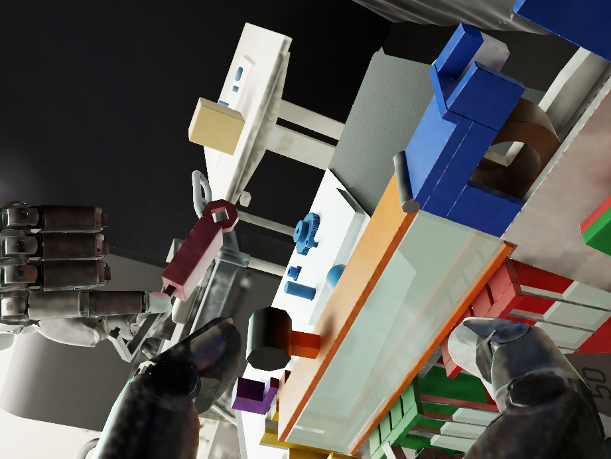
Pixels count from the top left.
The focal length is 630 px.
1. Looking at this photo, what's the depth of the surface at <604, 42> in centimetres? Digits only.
18.3
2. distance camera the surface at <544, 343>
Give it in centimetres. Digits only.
14.0
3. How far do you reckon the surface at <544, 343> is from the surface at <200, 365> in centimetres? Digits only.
8.4
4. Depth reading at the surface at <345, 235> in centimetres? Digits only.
72.0
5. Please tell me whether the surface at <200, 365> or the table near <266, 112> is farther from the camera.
table near <266, 112>
